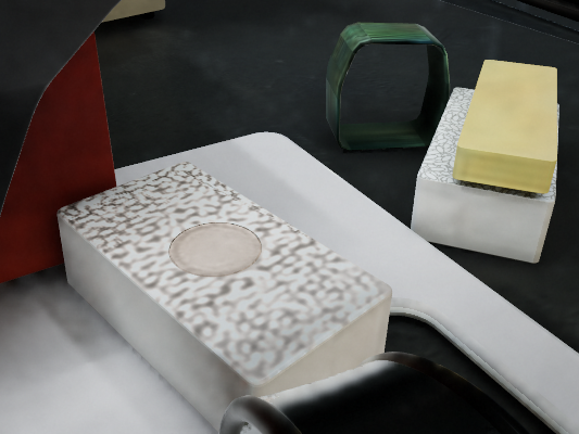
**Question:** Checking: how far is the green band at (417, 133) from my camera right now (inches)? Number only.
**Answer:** 9.6

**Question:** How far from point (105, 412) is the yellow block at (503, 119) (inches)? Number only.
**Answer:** 5.1

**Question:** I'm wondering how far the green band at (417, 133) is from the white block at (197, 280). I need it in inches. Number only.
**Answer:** 5.5

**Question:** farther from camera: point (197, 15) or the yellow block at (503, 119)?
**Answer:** point (197, 15)

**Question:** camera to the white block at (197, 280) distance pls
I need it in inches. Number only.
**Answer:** 5.1

